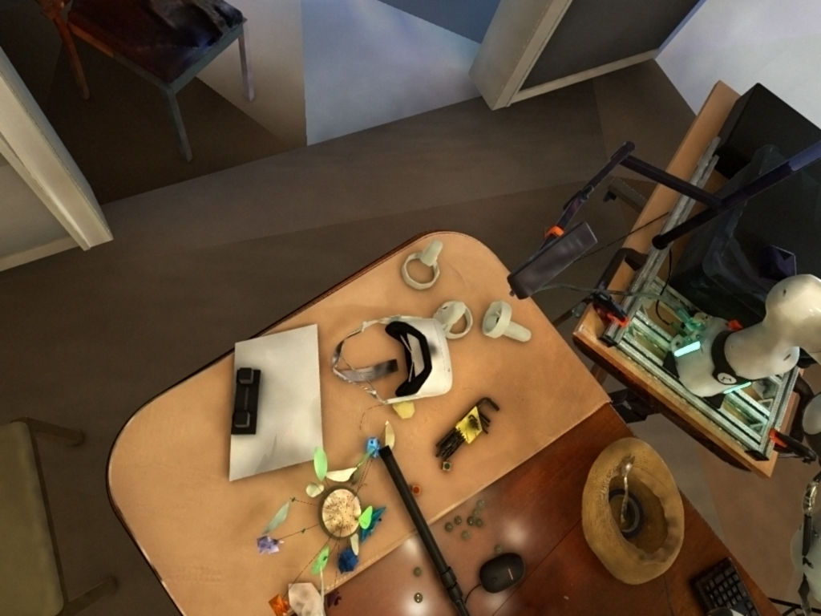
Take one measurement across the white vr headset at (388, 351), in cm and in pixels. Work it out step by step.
Physical size ≈ 19.4 cm
Edge pixels: (383, 317), (397, 401)
Apparent size = √((397 − 383)² + (401 − 317)²) = 85 px
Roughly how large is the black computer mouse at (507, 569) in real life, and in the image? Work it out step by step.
Physical size ≈ 10.6 cm
Edge pixels: (481, 582), (524, 562)
Apparent size = √((524 − 481)² + (582 − 562)²) = 47 px
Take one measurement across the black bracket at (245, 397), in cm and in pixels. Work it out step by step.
Physical size ≈ 13.7 cm
Edge pixels: (243, 435), (248, 367)
Apparent size = √((248 − 243)² + (435 − 367)²) = 68 px
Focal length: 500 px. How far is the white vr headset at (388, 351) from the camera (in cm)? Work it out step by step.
Depth = focal length × physical size / apparent size = 500 × 19.4 / 85 = 114.1 cm
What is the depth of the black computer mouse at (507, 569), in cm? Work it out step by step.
Depth = focal length × physical size / apparent size = 500 × 10.6 / 47 = 112.8 cm
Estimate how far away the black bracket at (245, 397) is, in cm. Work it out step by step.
Depth = focal length × physical size / apparent size = 500 × 13.7 / 68 = 100.7 cm
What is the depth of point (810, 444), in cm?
70.1
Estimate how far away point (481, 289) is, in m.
1.302
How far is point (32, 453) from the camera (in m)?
1.253
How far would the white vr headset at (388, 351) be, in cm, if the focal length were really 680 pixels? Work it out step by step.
Depth = focal length × physical size / apparent size = 680 × 19.4 / 85 = 155.2 cm
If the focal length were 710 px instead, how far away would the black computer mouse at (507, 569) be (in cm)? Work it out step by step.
Depth = focal length × physical size / apparent size = 710 × 10.6 / 47 = 160.1 cm
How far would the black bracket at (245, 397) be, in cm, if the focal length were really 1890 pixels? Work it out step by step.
Depth = focal length × physical size / apparent size = 1890 × 13.7 / 68 = 380.8 cm
